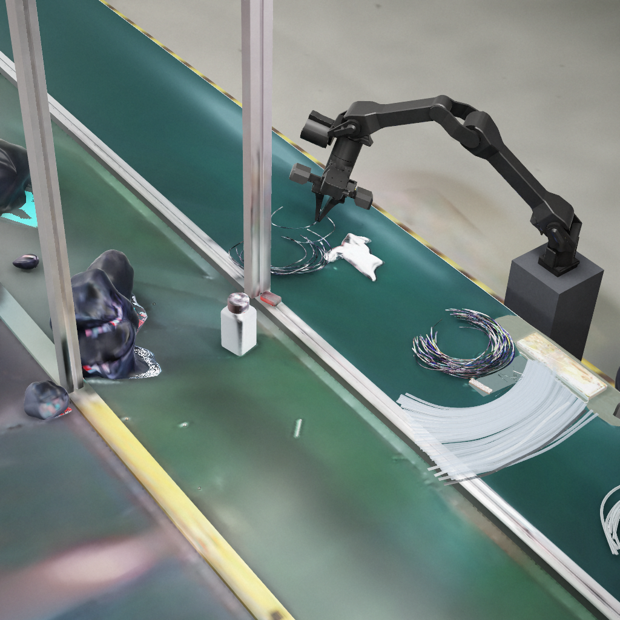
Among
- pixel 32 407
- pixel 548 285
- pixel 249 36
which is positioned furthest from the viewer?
pixel 548 285

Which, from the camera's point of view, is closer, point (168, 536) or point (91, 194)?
point (168, 536)

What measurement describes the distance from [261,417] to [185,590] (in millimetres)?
403

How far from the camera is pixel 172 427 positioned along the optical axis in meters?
2.163

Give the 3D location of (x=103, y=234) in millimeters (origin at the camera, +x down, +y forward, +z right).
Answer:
(-167, 2594, -455)

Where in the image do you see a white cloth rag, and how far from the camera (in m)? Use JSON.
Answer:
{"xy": [364, 258], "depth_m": 2.523}

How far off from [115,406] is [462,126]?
2.879 ft

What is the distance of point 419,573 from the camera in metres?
1.934

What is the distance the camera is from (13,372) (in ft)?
7.406

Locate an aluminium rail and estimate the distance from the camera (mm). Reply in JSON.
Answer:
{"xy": [375, 405], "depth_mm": 2193}

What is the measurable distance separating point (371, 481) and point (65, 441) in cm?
55.5

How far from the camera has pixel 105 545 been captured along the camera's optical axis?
6.419ft

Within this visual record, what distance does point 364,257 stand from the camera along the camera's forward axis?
8.283 ft

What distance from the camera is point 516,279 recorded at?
2.566 metres

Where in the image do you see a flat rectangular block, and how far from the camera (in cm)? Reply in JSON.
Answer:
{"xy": [524, 334], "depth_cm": 236.7}

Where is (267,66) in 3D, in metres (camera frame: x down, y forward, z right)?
(-0.429, 2.083, -0.075)

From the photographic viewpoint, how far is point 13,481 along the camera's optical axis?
2054mm

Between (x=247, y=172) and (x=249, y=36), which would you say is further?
(x=247, y=172)

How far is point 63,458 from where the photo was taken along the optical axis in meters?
2.098

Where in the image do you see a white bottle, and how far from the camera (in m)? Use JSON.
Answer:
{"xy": [243, 341], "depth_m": 2.291}

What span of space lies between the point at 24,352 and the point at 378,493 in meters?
0.758
